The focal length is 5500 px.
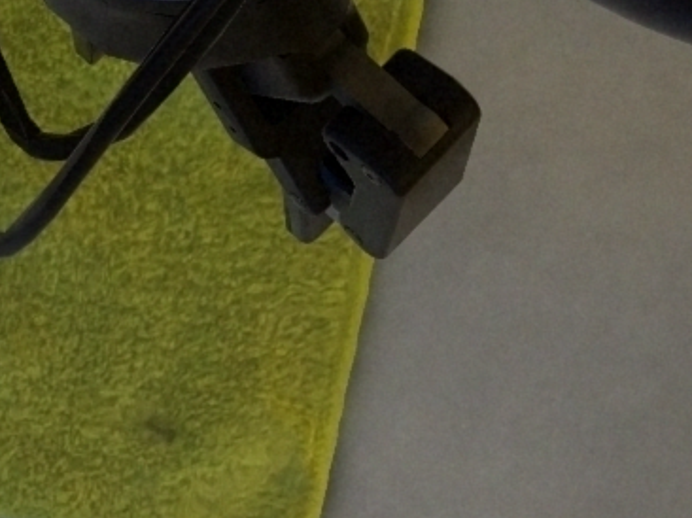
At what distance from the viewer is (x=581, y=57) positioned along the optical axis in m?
1.485

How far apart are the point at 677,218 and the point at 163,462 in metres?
0.155

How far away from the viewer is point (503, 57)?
1485 mm

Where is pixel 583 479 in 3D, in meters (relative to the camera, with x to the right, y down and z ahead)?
(0.062, 0.058, 1.440)

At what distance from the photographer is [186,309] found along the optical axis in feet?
4.756

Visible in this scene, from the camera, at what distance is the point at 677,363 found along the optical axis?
145.3 centimetres

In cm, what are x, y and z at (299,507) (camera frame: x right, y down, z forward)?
(-1.2, 6.5, 142.9)

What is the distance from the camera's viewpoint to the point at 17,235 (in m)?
1.019

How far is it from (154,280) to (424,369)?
2.96 inches

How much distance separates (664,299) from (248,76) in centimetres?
31.5

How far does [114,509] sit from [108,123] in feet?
1.528

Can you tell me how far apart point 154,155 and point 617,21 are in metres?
0.132

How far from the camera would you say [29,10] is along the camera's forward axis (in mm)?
1481

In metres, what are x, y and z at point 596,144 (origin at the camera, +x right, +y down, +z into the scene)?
(0.067, -0.031, 1.476)

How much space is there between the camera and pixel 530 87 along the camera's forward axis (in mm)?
1481

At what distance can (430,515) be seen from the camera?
1.435 meters

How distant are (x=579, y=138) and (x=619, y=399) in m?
0.075

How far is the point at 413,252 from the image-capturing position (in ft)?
4.798
